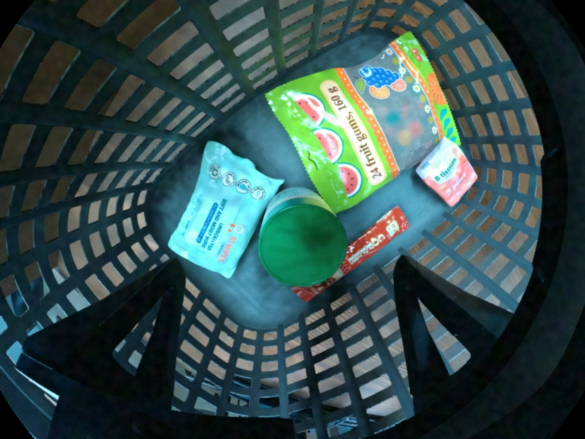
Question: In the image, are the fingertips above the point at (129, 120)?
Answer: no

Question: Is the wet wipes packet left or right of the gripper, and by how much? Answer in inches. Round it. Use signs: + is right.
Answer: -3

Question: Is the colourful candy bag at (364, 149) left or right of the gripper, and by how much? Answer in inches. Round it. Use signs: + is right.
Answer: +3

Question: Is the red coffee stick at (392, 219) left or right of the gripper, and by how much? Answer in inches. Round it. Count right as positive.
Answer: +5

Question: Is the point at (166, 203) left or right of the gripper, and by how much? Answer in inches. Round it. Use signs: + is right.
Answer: -5

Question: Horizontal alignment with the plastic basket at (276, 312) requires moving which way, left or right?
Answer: left

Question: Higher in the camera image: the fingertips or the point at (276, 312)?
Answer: the fingertips

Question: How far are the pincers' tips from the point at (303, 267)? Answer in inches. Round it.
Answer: 3

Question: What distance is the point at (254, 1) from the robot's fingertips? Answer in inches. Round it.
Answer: 5

